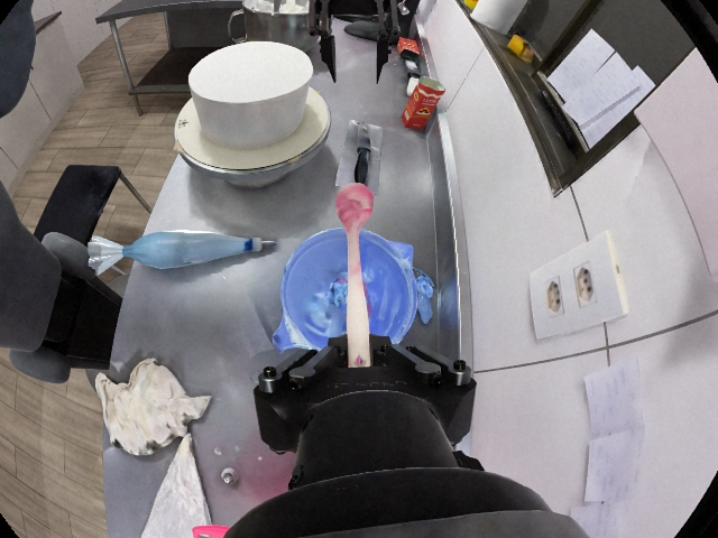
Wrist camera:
What is the depth value of the crumpled white cloth at [154, 409] in centimeters? Roughly is fine. Tell me briefly. Answer: Maybe 34 cm.
Tell me by how much the black handled knife at [360, 166] is farther from the camera than the spoon at [353, 216]. Measure in centimeters. Roughly is fine. Tell me briefly. Answer: Roughly 30 cm farther from the camera.
Find how much deeper the cream round cake board at [315, 127] is than the light blue piping bag at [169, 244] in this image. Measure in centimeters. Roughly is fine. Tell me briefly. Answer: 7 cm more distance.
Need to know the nearer one: the white frosted cake at [272, 79] or point [347, 139]. Answer in a sentence. Answer: The white frosted cake at [272, 79] is the nearer one.
What's the straight distance from the black handled knife at [360, 166] over to the cream round cake board at [315, 127] in centimeters? Roughly is fine. Tell me briefly. Answer: About 14 cm apart.
I want the one farther from the camera, point [209, 423] or point [454, 186]. Tell me briefly. Answer: Point [454, 186], I'd say.
How far does the camera sit from point [122, 387] in centimeters? Roughly is fine. Answer in a sentence. Answer: That's 34 cm.
